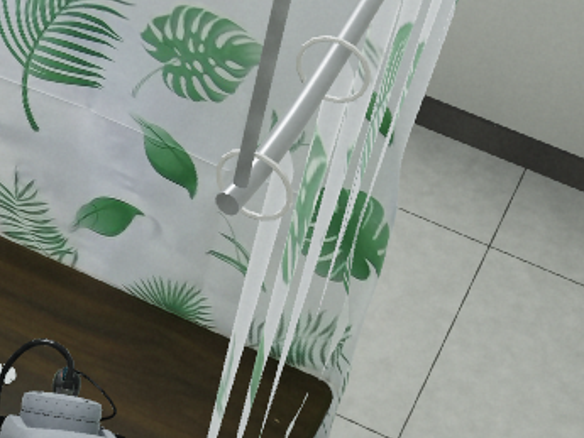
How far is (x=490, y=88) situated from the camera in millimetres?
3383

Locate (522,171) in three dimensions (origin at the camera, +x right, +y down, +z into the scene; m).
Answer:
(0.520, -0.107, 3.458)

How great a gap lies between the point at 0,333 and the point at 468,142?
5.877ft

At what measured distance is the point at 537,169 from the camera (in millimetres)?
3457

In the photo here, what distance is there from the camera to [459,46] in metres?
3.343

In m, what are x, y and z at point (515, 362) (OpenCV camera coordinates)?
(0.446, 0.289, 3.044)

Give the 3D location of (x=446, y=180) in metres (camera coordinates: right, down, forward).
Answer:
(0.343, -0.087, 3.390)

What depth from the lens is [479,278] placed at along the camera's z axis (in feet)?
10.475

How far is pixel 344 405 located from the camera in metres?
2.883

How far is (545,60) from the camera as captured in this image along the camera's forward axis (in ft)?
10.768

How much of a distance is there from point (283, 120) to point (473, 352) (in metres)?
2.299

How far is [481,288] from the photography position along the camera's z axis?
3.173 metres

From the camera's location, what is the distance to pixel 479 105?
342.2 cm

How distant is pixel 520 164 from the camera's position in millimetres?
3466
